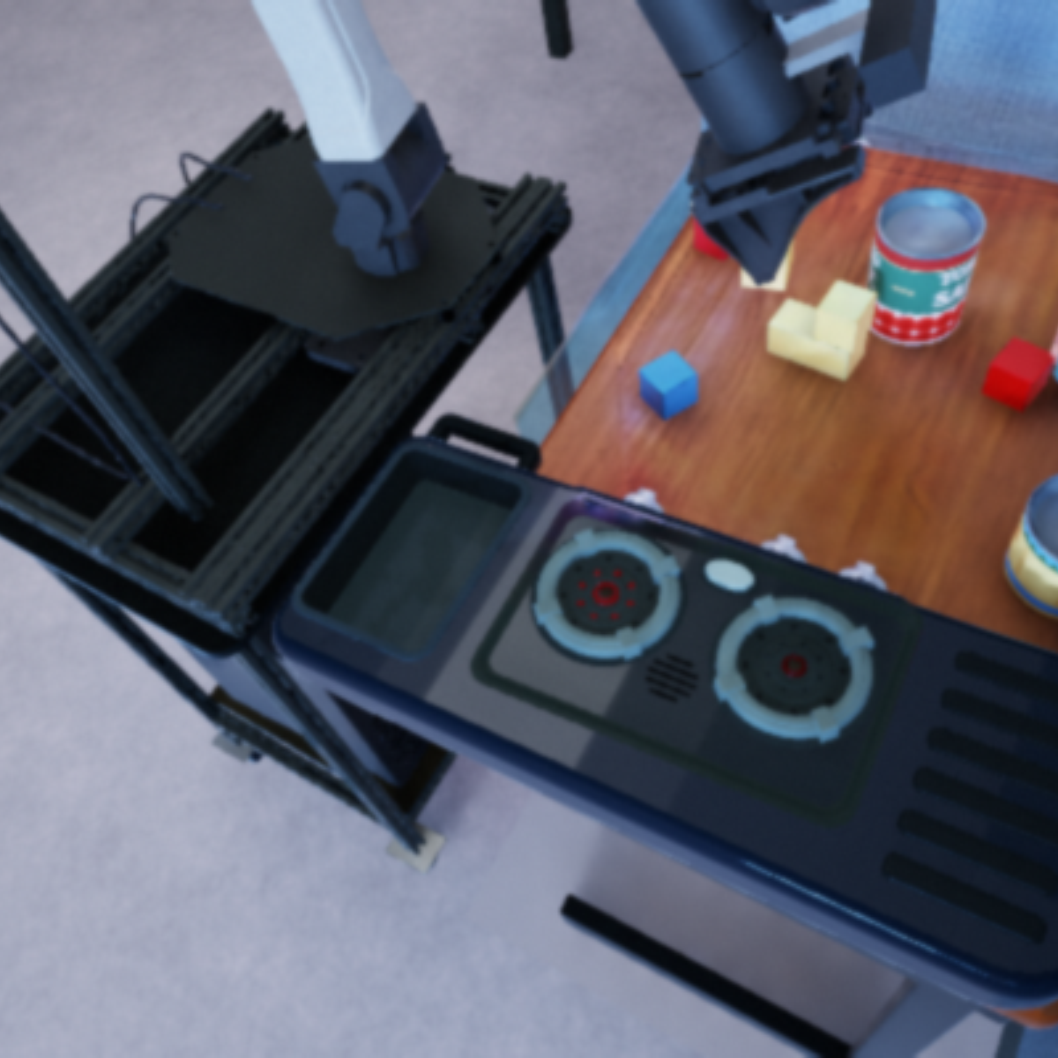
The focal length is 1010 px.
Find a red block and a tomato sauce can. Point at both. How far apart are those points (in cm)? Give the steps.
Red block: at (1024, 368), depth ≈ 64.6 cm
Tomato sauce can: at (932, 228), depth ≈ 67.0 cm
Difference across the image ≈ 10.8 cm
Depth difference = 67.0 − 64.6 = 2.4 cm
Total distance = √(difference across the image² + depth difference²) = √(10.8² + 2.4²) = 11.1 cm
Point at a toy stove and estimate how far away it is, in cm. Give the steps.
Position in the image: (749, 752)
Edges: (658, 851), (798, 561)
Size in pixels = √((798 − 658)² + (851 − 561)²) = 322 px
Actual size ≈ 18.0 cm
Depth = focal length × actual size ÷ size in pixels = 1010 × 18.0 ÷ 322 = 56.5 cm
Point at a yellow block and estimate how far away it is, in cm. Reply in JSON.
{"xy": [792, 329], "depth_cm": 69.7}
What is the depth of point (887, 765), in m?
0.510
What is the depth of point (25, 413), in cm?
80.8
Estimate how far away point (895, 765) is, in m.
0.509
